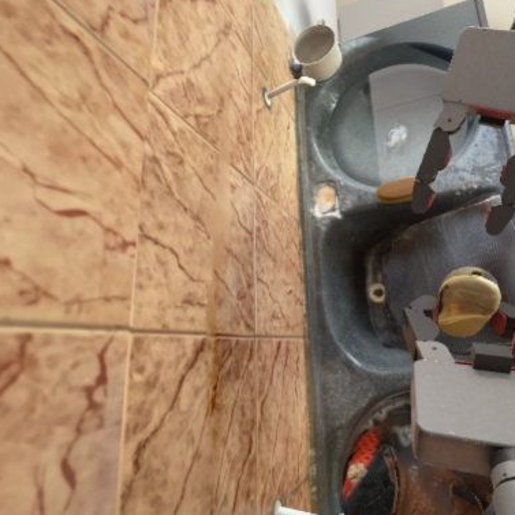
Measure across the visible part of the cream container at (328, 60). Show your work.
Physical size ≈ 17.0 cm
Opposite edges: (302, 31), (336, 75)
Size in the image = √((336 − 302)² + (75 − 31)²) = 56 px
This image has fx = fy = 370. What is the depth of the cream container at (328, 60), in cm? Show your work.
Distance from the camera = focal length × physical size ÷ size in the image = 370 × 17.0 ÷ 56 = 112.3 cm
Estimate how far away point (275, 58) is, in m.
1.028
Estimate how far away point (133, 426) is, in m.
0.401
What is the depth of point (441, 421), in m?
0.365
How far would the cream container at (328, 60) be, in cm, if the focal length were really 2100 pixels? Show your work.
Distance from the camera = focal length × physical size ÷ size in the image = 2100 × 17.0 ÷ 56 = 637.5 cm
